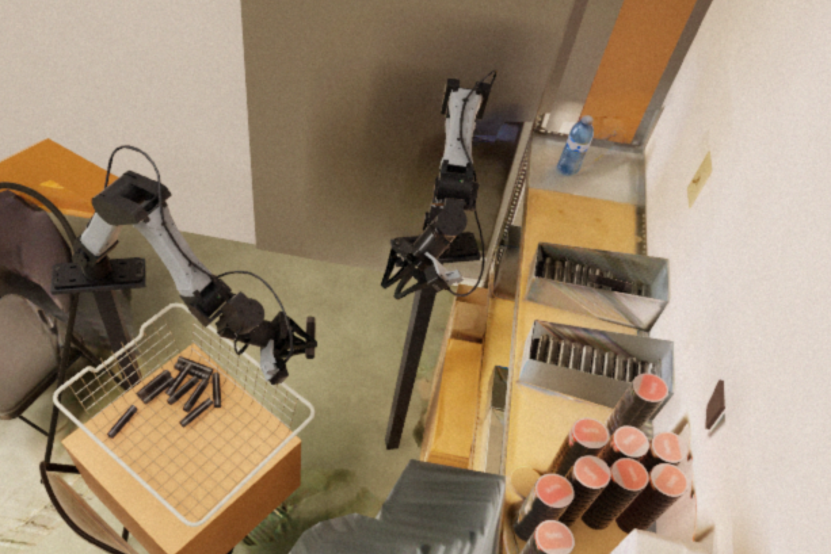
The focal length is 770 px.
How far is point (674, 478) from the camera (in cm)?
135.8
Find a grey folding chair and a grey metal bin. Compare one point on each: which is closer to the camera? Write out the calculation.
Grey folding chair: at (10, 233), depth: about 228.2 cm
Grey metal bin: at (582, 382), depth: about 161.4 cm
Compare the depths: 161.4 < 228.2
Closer: grey metal bin
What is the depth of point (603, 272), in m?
1.82
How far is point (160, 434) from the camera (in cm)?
192.7
